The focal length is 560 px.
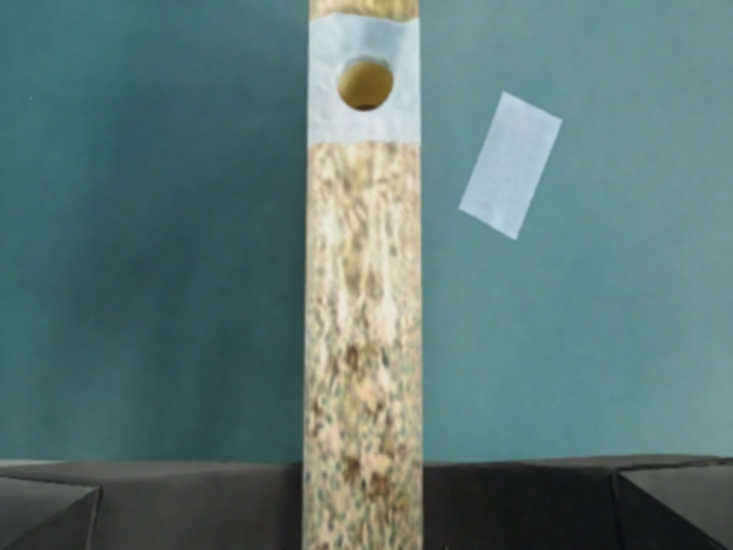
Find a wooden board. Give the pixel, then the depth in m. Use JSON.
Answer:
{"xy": [362, 384], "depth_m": 0.073}

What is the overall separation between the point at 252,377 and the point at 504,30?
0.375 ft

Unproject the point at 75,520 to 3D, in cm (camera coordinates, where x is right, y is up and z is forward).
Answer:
(-1.6, -1.4, 3.1)

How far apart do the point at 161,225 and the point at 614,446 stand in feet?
0.428

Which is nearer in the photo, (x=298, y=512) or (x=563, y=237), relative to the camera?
(x=298, y=512)

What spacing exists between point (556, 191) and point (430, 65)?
4.8cm

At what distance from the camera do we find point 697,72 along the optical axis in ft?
0.492

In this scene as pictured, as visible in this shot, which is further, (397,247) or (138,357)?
(138,357)

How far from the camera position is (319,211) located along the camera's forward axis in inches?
2.99

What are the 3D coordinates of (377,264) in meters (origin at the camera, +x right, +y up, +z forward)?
(0.001, 0.001, 0.075)

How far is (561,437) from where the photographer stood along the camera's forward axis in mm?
142

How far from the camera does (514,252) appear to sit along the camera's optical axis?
14.6cm

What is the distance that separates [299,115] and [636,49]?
0.093m

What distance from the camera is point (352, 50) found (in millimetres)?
78

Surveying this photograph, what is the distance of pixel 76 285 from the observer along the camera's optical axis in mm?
144

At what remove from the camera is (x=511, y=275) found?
0.477ft

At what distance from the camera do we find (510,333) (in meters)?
0.144

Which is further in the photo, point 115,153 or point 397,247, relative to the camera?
point 115,153
